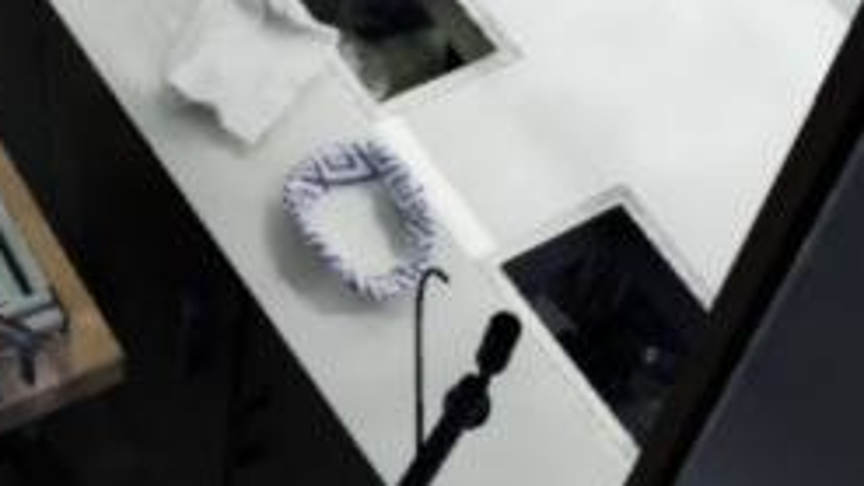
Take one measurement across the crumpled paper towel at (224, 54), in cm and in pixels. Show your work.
Physical size ≈ 13.2 cm
Edges: (185, 31), (294, 94)
Size in pixels = sqrt((294 - 185)^2 + (94 - 31)^2) = 126 px
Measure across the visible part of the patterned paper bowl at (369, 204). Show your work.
Physical size ≈ 11.5 cm
Edges: (321, 251), (412, 178)
Size in pixels = sqrt((412 - 321)^2 + (251 - 178)^2) = 117 px
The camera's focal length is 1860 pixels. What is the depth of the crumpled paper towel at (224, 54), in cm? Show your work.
Distance from the camera = focal length * physical size / size in pixels = 1860 * 13.2 / 126 = 194.9 cm
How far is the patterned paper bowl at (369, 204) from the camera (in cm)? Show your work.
Distance from the camera = focal length * physical size / size in pixels = 1860 * 11.5 / 117 = 182.8 cm
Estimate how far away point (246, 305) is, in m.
1.79
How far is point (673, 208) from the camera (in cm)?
187.7
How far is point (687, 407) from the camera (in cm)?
113.3
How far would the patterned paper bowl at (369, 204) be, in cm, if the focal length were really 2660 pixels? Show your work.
Distance from the camera = focal length * physical size / size in pixels = 2660 * 11.5 / 117 = 261.5 cm
